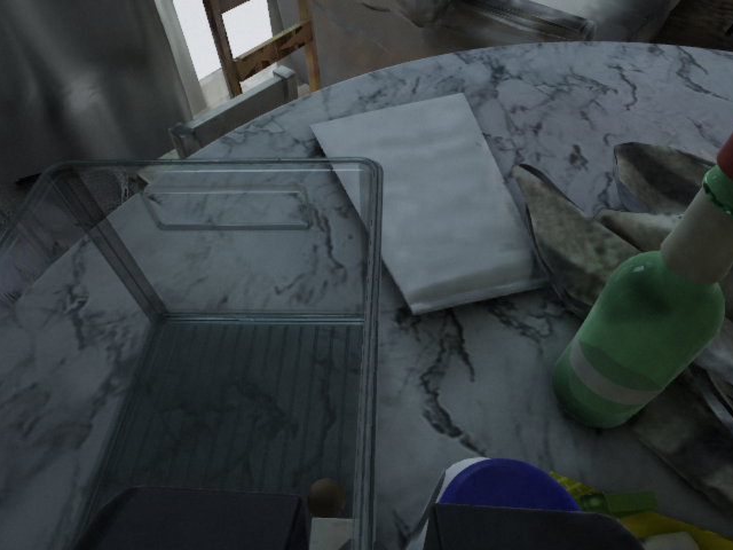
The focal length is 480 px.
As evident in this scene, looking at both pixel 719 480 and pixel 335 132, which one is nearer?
pixel 719 480

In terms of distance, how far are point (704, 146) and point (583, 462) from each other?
0.328 m

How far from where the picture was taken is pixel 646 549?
22.6 centimetres

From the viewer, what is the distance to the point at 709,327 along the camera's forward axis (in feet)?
0.649

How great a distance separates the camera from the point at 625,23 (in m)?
1.358

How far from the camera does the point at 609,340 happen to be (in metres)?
0.222

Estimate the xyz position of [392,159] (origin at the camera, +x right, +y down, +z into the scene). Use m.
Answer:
(0.021, -0.095, 0.395)

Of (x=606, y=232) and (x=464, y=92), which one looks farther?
(x=464, y=92)

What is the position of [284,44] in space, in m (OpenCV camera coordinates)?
(-0.200, -0.565, 1.170)

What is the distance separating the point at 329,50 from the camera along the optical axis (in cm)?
145.2

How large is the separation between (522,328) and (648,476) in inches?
4.11

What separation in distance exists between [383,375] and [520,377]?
0.084m

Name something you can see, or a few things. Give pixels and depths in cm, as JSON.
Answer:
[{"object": "green bottle", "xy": [675, 325], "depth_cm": 19.7}]

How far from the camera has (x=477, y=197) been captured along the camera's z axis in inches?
14.56

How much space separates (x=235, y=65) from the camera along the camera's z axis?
1.096m

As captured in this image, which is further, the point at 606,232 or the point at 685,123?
the point at 685,123

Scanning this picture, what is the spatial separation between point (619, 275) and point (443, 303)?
0.114m

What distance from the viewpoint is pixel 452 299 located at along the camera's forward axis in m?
0.311
